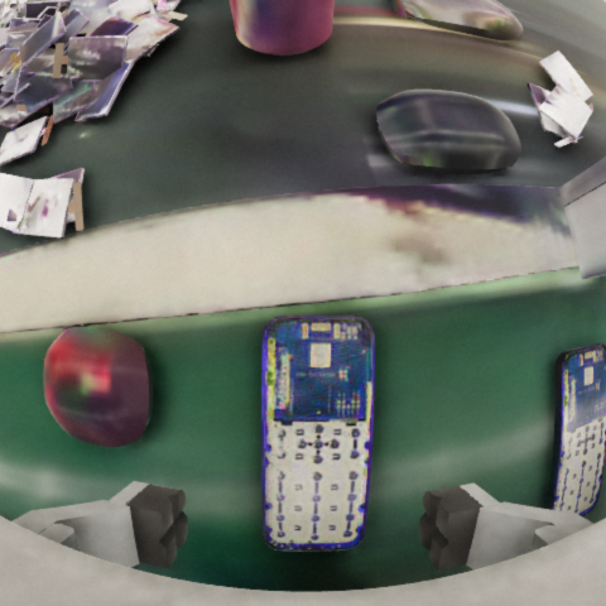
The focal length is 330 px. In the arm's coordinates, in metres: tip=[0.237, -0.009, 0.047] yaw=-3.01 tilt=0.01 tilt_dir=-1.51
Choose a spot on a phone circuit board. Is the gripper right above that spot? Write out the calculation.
Phone circuit board: pixel (309, 402)
Spot straight below the gripper: (302, 454)
Error right in the image ≈ 0.002 m
Error up in the image ≈ 0.024 m
Image right, in the arm's axes = (cos(yaw), sin(yaw)) = (cos(-3.01), sin(-3.01)) = (-0.991, -0.131)
Image up, in the arm's axes = (-sin(yaw), cos(yaw)) = (0.131, -0.991)
Move = error right * image right + error up * image up = 0.002 * (-0.991, -0.131) + 0.024 * (0.131, -0.991) = (0.001, -0.024) m
Target = tip + move = (0.237, -0.009) + (0.001, -0.024) = (0.238, -0.033) m
Distance to move = sqrt(0.001^2 + (-0.024)^2) = 0.024 m
Lined up (within 0.02 m)? 0.024 >= 0.02, so no
